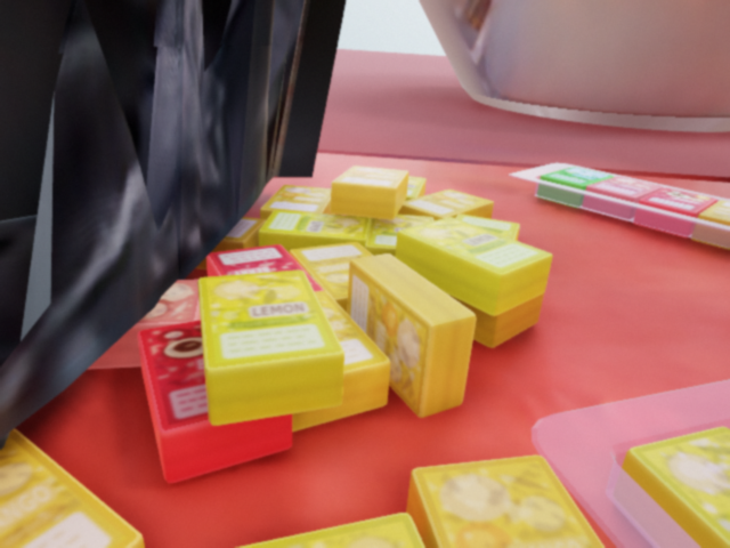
A straight line from point <213, 304> to the small yellow-orange box at <420, 348> would be 0.029 metres long.
Measured from the camera, the small yellow-orange box at <420, 348> is 0.076 metres away.
The z-distance from the camera to the yellow box at <302, 356> is 0.063 metres.
